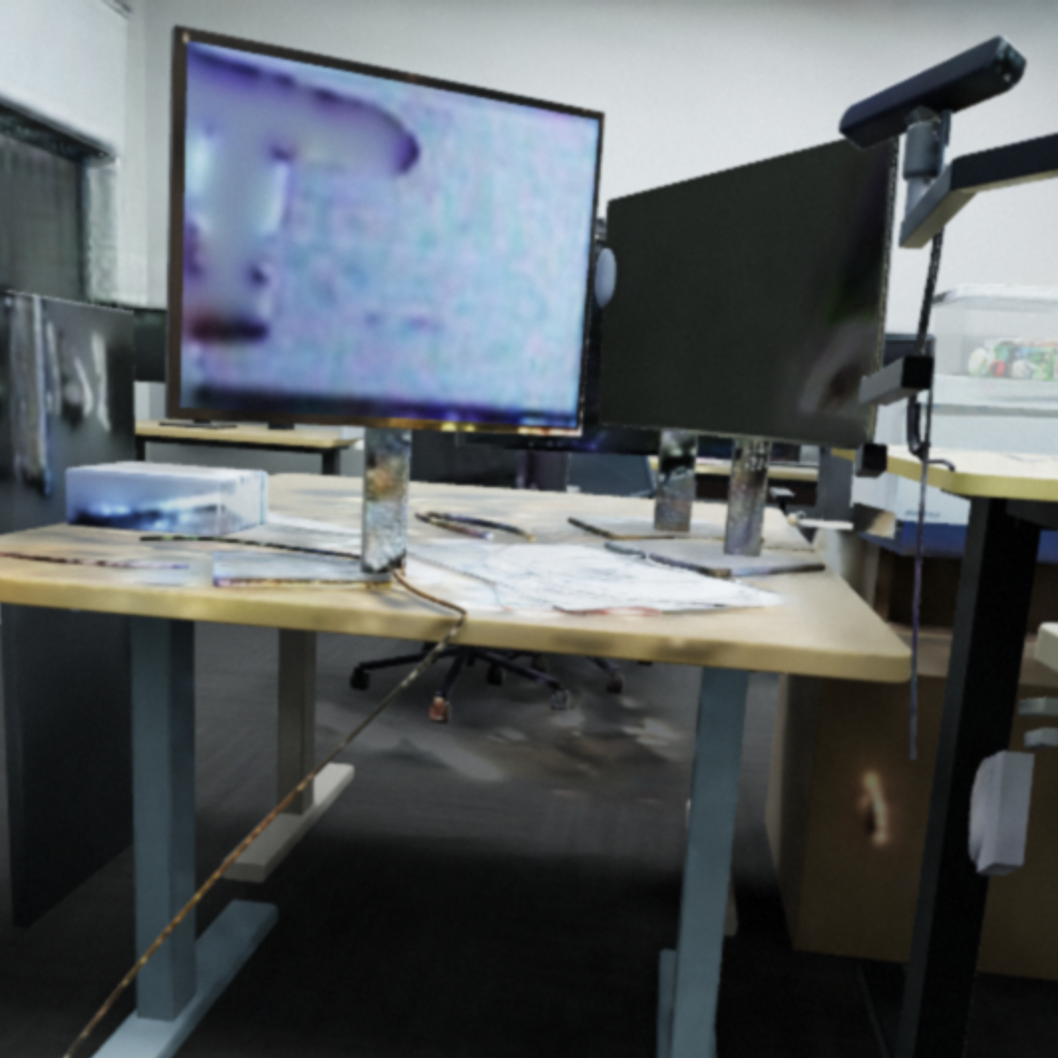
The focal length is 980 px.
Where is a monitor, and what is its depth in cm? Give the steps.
Position in the image: (796, 321)
Endpoints: (735, 576), (754, 161)
Span in pixels = √((754 − 735)² + (576 − 161)²) = 415 px
Actual span ≈ 51.7 cm
Depth = focal length × actual span / span in pixels = 980 × 51.7 / 415 = 122.1 cm
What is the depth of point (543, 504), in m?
1.966
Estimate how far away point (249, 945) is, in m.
1.603
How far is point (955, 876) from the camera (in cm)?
118.8
